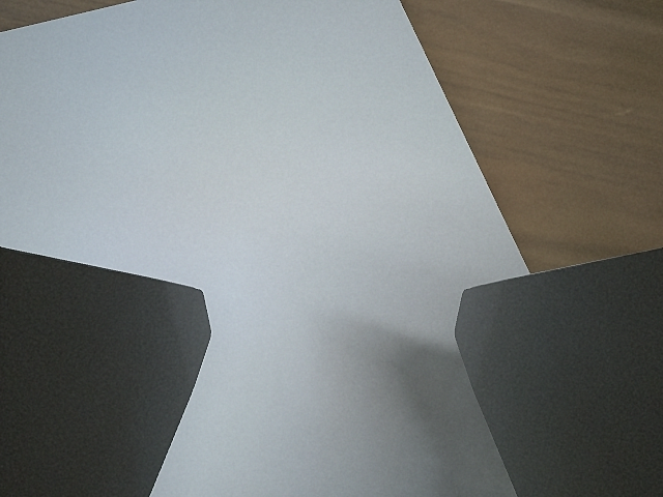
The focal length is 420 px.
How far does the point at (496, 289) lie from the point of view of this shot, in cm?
6.3 cm from the camera.
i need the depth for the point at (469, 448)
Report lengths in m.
Estimated at 0.130 m.
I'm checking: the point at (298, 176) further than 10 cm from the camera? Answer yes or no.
yes
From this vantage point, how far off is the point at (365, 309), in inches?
Around 5.6 in.
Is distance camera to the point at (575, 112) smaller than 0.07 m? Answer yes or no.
no
